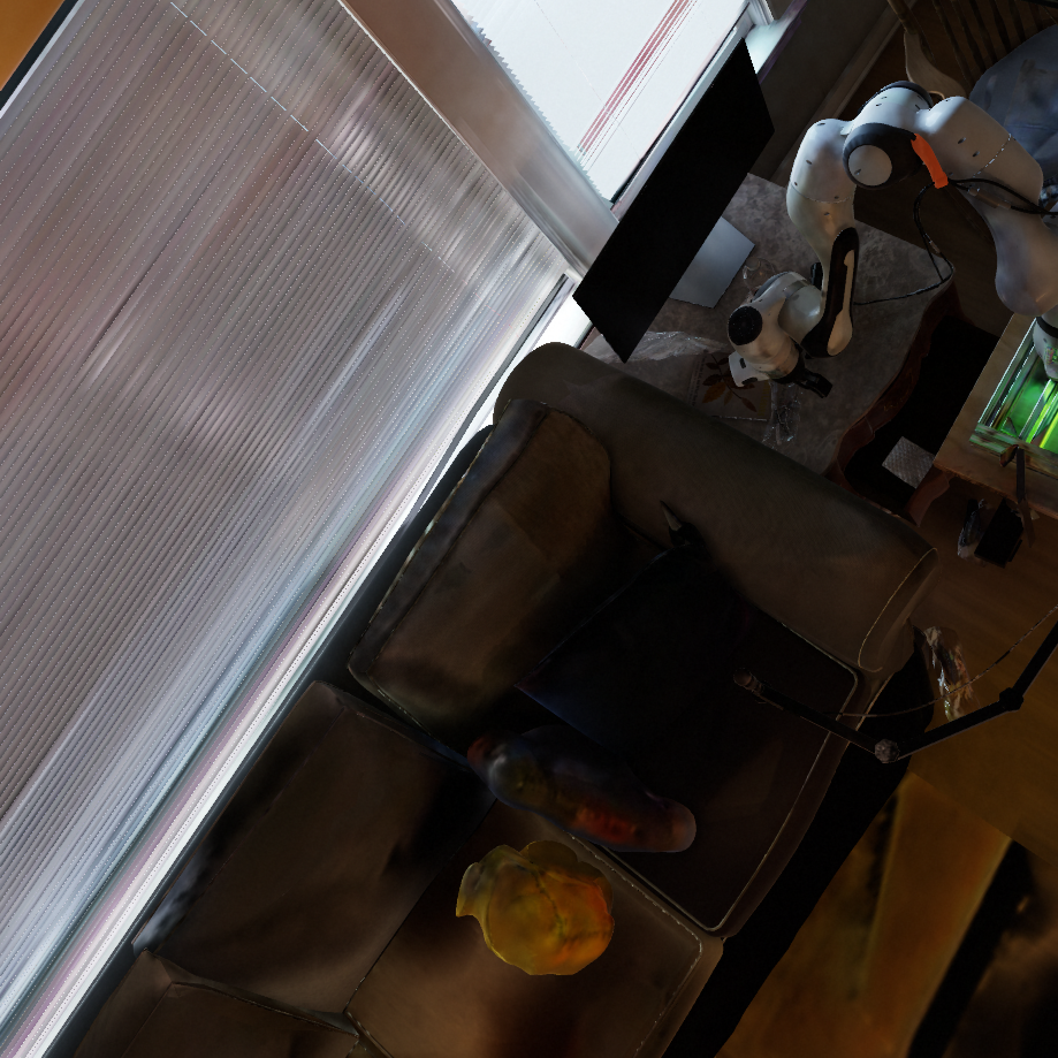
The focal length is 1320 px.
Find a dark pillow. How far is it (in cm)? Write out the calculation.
Position in the image: (625, 698)
Endpoints: (576, 728), (711, 556)
Span in the image = √((711 - 576)² + (728 - 556)²) = 219 px
Physical span ≈ 44.0 cm
Depth = focal length · physical span / span in the image = 1320 · 44.0 / 219 = 265.2 cm
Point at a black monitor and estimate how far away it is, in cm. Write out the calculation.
Position in the image: (671, 223)
Endpoints: (612, 348), (767, 110)
Span in the image = √((767 - 612)² + (348 - 110)²) = 284 px
Physical span ≈ 60.6 cm
Depth = focal length · physical span / span in the image = 1320 · 60.6 / 284 = 281.7 cm
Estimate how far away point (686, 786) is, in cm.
271.0
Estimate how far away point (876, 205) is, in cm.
343.4
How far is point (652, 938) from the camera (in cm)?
264.9
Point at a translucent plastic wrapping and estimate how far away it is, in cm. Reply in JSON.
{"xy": [669, 341], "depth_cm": 285.7}
